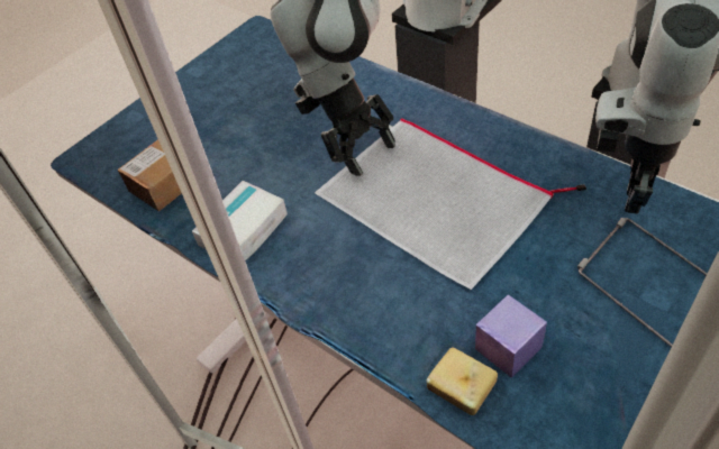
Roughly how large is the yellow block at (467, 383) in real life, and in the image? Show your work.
Real size ≈ 8.2 cm
Opposite edges: (437, 365), (487, 395)
Apparent size = √((487 - 437)² + (395 - 365)²) = 58 px
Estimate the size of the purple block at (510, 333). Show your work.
Real size ≈ 9.7 cm
Opposite edges: (489, 360), (530, 310)
Apparent size = √((530 - 489)² + (360 - 310)²) = 65 px
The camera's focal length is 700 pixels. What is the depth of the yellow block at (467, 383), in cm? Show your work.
Depth = focal length · real size / apparent size = 700 · 8.2 / 58 = 99.0 cm
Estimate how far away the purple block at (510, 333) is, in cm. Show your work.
Depth = focal length · real size / apparent size = 700 · 9.7 / 65 = 104.5 cm
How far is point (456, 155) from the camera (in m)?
1.307
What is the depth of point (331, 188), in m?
1.285
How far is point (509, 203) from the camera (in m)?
1.219
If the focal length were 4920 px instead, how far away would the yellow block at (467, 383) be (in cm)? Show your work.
Depth = focal length · real size / apparent size = 4920 · 8.2 / 58 = 695.6 cm
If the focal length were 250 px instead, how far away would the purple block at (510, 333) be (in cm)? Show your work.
Depth = focal length · real size / apparent size = 250 · 9.7 / 65 = 37.3 cm
